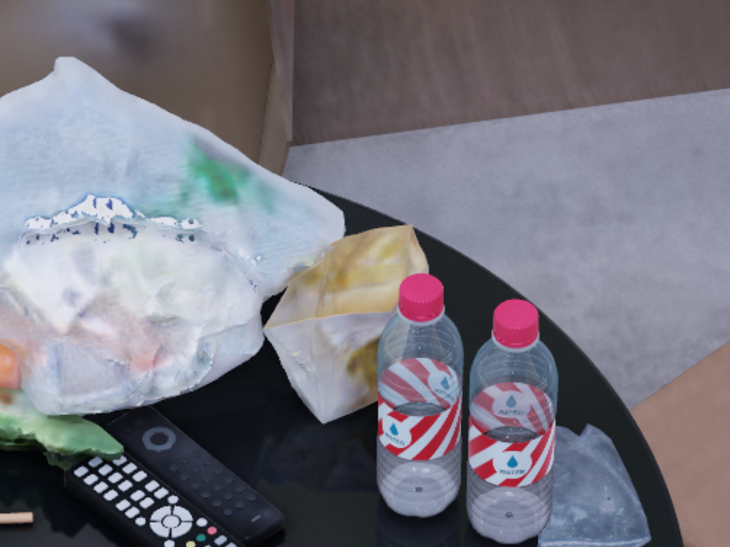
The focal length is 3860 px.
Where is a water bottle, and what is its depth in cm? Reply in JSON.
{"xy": [416, 437], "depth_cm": 271.2}
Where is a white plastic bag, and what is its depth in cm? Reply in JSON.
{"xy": [34, 188], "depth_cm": 287.5}
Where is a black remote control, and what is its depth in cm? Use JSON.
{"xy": [147, 502], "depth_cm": 277.0}
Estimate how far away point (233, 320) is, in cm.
279.4
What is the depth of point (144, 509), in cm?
276.7
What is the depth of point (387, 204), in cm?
363.5
